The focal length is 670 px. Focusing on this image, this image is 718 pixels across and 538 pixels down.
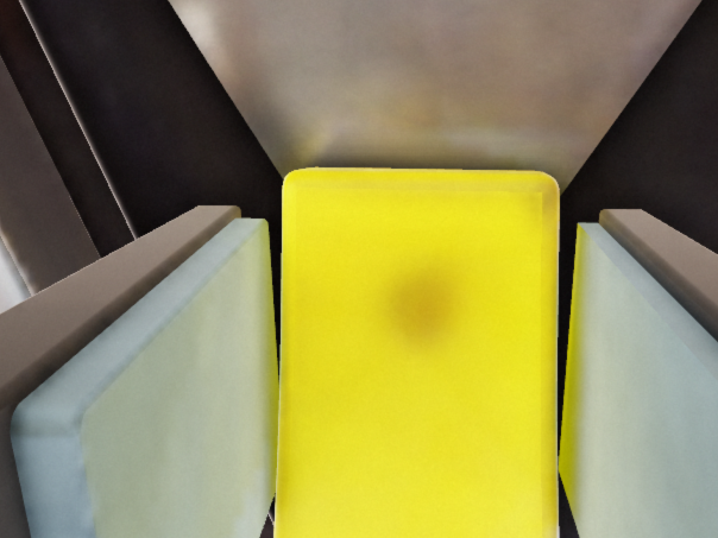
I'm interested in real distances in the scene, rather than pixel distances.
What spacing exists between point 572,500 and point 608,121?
0.122 ft

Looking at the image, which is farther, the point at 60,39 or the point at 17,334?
the point at 60,39

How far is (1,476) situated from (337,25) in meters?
0.049

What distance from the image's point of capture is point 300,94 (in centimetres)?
6.6

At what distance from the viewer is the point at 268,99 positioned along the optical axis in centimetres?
6.7

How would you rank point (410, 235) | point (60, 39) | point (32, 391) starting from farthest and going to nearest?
point (60, 39) → point (410, 235) → point (32, 391)

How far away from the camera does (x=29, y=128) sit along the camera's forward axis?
0.430ft

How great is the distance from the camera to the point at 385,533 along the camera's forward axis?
0.066 m

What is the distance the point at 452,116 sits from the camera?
0.210 ft

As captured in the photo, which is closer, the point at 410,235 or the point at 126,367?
the point at 126,367

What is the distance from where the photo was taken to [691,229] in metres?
0.082

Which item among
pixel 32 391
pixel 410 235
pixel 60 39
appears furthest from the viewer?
pixel 60 39

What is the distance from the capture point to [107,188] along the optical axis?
133 millimetres

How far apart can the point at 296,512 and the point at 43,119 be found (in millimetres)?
98

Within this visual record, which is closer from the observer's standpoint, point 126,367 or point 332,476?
point 126,367

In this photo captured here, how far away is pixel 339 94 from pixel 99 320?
0.115 ft

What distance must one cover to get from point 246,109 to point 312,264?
0.057 ft

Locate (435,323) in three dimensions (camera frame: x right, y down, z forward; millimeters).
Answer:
(7, 5, 62)

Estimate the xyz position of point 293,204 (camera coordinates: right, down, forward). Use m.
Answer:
(-0.006, -0.006, 0.062)

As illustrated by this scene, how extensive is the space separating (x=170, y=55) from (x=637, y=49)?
54 millimetres

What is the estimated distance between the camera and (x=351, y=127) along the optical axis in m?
0.066

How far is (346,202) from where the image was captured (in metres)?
0.061

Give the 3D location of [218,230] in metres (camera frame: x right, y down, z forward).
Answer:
(-0.012, -0.003, 0.061)
